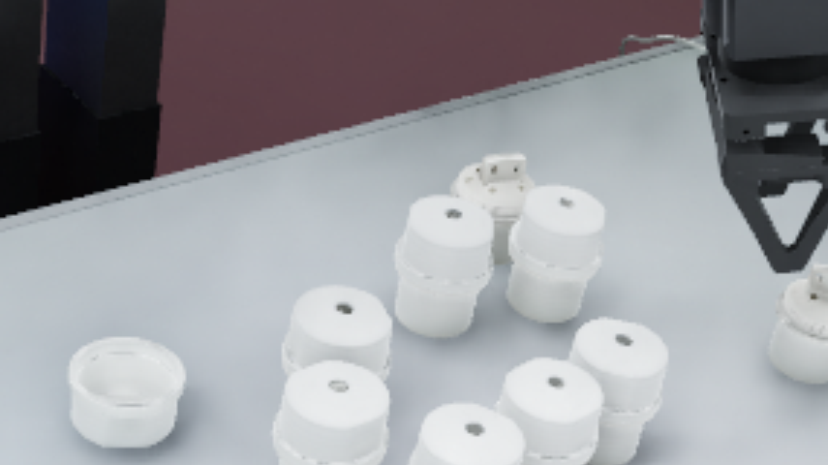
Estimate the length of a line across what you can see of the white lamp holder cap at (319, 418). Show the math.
Actual span: about 4.8 cm
Endpoints: (276, 418), (385, 418)
Span in the image = 385 - 276 = 109 px
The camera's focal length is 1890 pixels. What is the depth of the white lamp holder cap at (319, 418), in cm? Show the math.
Depth = focal length * actual span / span in the image = 1890 * 4.8 / 109 = 83.2 cm
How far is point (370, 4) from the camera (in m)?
2.80
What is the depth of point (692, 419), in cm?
96.9
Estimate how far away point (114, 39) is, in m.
1.29
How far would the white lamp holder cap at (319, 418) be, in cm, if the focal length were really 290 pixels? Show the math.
Depth = focal length * actual span / span in the image = 290 * 4.8 / 109 = 12.8 cm
